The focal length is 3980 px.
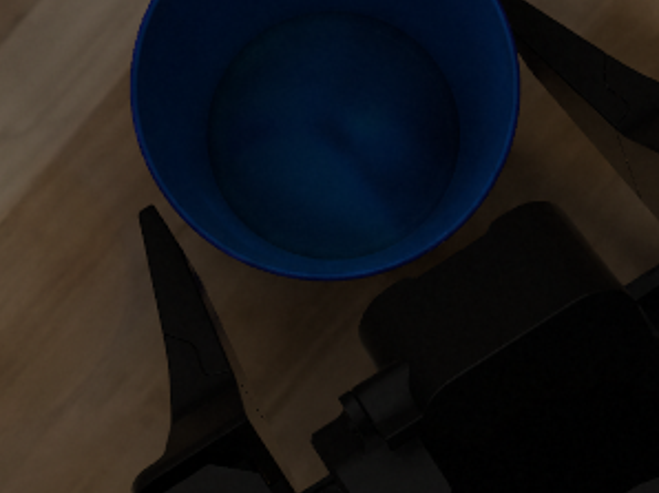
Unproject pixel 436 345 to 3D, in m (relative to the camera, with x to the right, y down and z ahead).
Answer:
(0.020, 0.019, 0.757)

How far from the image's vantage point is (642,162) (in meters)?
0.844

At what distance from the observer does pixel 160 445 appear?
92.5 cm

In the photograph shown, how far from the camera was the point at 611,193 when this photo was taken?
0.929 metres

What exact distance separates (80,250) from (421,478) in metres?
0.194

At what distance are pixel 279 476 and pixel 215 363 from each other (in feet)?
0.091

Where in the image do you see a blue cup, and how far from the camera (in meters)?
(310,158), 0.925 meters

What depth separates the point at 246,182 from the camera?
0.925m

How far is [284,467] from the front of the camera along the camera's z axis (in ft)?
2.811

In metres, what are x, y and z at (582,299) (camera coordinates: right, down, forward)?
(0.048, 0.010, 0.751)

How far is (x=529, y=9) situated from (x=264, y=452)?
0.380 feet

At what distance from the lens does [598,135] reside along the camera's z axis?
866 mm

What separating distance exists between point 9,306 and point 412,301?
18.5 cm

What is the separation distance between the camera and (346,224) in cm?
92.4

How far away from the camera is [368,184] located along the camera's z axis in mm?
924
